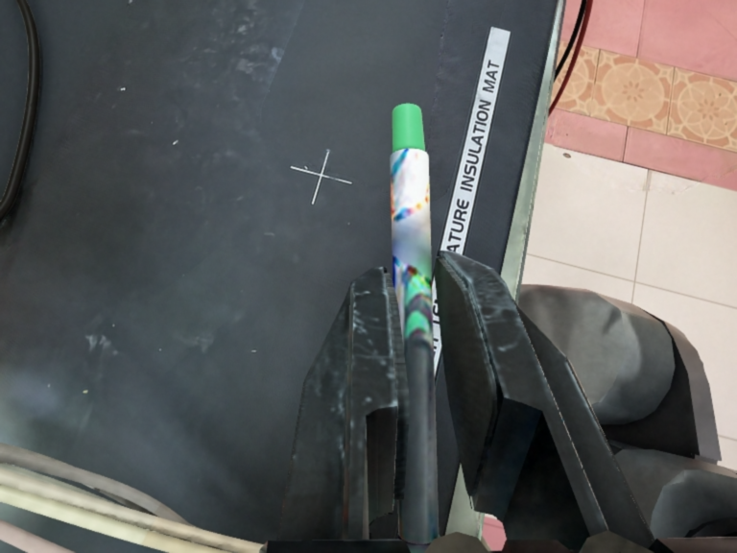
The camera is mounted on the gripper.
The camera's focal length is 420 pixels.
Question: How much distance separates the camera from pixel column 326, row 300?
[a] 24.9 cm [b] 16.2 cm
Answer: b

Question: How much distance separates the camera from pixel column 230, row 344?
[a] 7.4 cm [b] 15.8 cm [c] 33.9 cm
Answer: b

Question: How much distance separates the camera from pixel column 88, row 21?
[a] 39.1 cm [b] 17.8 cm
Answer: b

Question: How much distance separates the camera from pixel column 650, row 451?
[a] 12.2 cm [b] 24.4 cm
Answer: b

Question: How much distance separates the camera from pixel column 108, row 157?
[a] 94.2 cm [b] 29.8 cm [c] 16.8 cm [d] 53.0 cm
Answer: c

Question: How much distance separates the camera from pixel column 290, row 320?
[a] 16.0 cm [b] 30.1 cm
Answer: a

